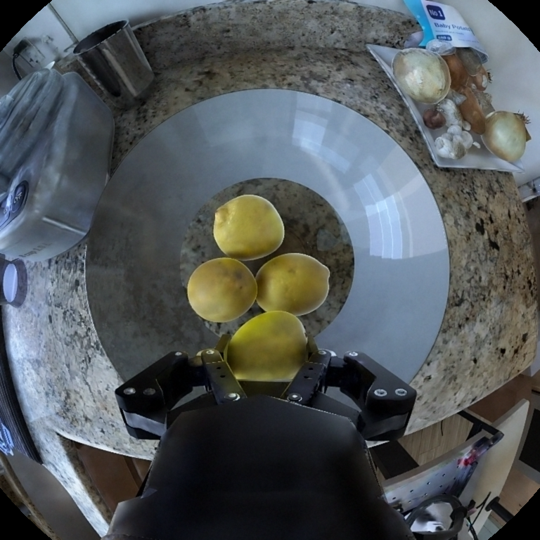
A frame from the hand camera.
**In this camera frame, is the steel cup at (121, 62) above or below where the gripper is pointing, i.e. should it move up or down? Reply in plain English.**
Looks like up.

**Euclidean distance, fingertips → the onion at (434, 80)? Reply in plain English.**
It's 0.383 meters.

**Does the steel cup at (121, 62) appear on the right-hand side relative to the gripper? Answer yes or no.**
no

**Approach-axis distance from fingertips to the steel cup at (121, 62), please. Reply in plain English.**
I'd say 0.031 meters.

